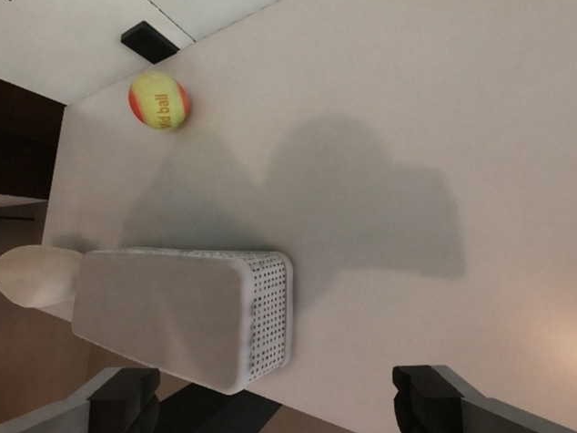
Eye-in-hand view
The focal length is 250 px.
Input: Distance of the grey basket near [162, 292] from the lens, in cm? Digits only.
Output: 21.2
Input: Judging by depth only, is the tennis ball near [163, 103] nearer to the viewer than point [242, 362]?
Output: No
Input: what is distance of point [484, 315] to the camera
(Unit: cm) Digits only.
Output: 16.8
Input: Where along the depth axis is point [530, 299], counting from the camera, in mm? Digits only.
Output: 159
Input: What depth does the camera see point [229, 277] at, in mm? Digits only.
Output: 181
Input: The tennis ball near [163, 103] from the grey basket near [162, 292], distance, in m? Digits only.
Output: 0.200
